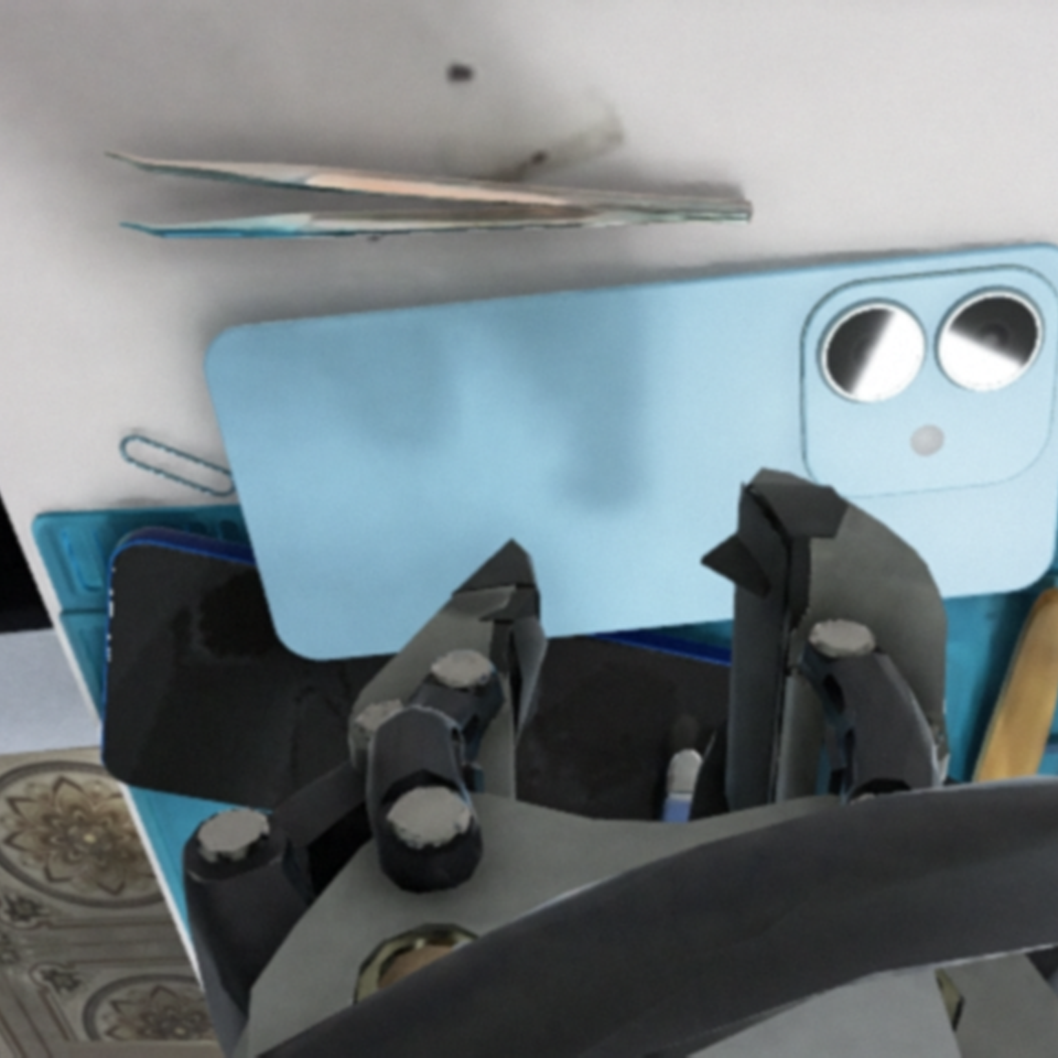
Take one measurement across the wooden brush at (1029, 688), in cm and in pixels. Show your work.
Physical span: about 1.2 cm
Edge pixels: (1004, 681), (1057, 697)
Apparent span = sqrt((1057 - 1004)^2 + (697 - 681)^2) = 55 px
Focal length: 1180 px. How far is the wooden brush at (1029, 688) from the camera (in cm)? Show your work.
Depth = focal length * physical span / apparent span = 1180 * 1.2 / 55 = 25.7 cm
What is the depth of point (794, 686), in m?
0.143
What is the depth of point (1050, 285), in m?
0.217
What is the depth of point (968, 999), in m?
0.100
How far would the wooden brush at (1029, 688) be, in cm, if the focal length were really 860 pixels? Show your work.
Depth = focal length * physical span / apparent span = 860 * 1.2 / 55 = 18.8 cm
